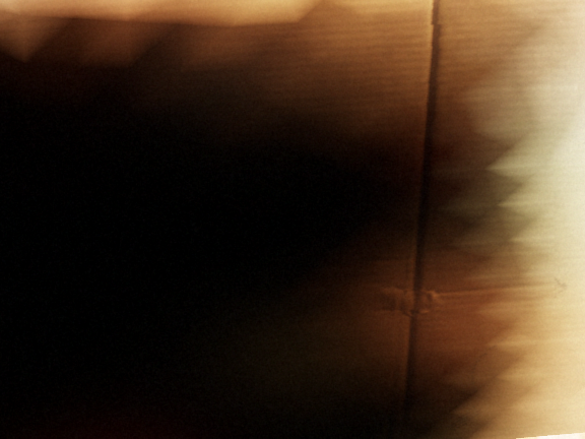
Prompt: What distance separates the point at 44,191 from the camera in meters?
Response: approximately 1.95 m

Prompt: Can you tell how far the point at 224,332 is from the camera in meters?
Response: approximately 2.07 m

Prompt: Give me the depth of the point at 148,306. (Unit: meters)
Response: approximately 2.04 m

